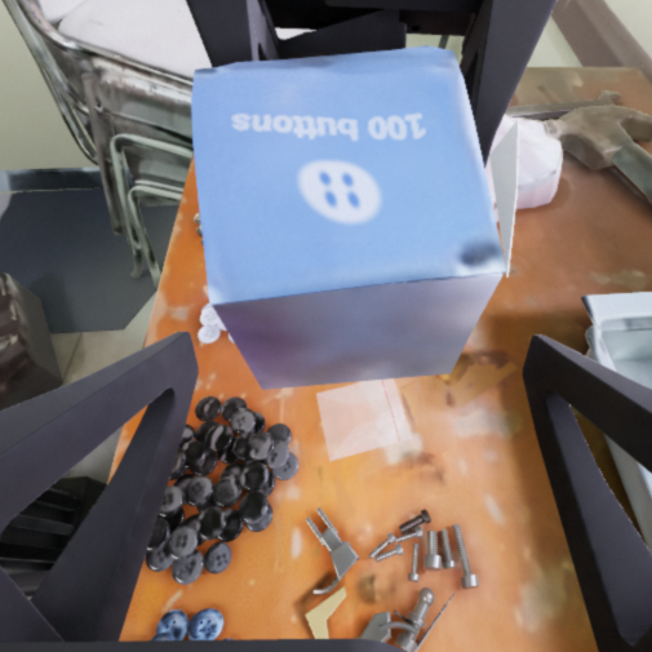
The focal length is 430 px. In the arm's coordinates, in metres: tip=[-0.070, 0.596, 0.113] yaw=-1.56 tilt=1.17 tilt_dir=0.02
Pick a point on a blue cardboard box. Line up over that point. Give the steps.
Blue cardboard box: pixel (394, 187)
Spot straight below the gripper: (365, 475)
Error right in the picture ≈ 0.008 m
Error up in the picture ≈ 0.027 m
Picture right, in the arm's axes = (cos(yaw), sin(yaw)) = (cos(-1.56), sin(-1.56)) = (0.011, -1.000)
Picture up, in the arm's axes = (-sin(yaw), cos(yaw)) = (1.000, 0.011)
Move = error right × picture right + error up × picture up = 0.008 × (0.011, -1.000) + 0.027 × (1.000, 0.011) = (0.027, -0.008) m
Goal = tip + move = (-0.070, 0.596) + (0.027, -0.008) = (-0.043, 0.588) m
Length of the move = √(0.027² + (-0.008)²) = 0.028 m
Lined up to begin with (within 0.02 m)? 0.028 ≥ 0.02, so no
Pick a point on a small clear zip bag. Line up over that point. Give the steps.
Small clear zip bag: pixel (368, 421)
Spot straight below the gripper: (365, 475)
Error right in the picture ≈ 0.002 m
Error up in the picture ≈ 0.028 m
Picture right, in the arm's axes = (cos(yaw), sin(yaw)) = (cos(-1.56), sin(-1.56)) = (0.011, -1.000)
Picture up, in the arm's axes = (-sin(yaw), cos(yaw)) = (1.000, 0.011)
Move = error right × picture right + error up × picture up = 0.002 × (0.011, -1.000) + 0.028 × (1.000, 0.011) = (0.028, -0.002) m
Goal = tip + move = (-0.070, 0.596) + (0.028, -0.002) = (-0.042, 0.594) m
Length of the move = √(0.028² + (-0.002)²) = 0.028 m
Lined up to begin with (within 0.02 m)? 0.028 ≥ 0.02, so no
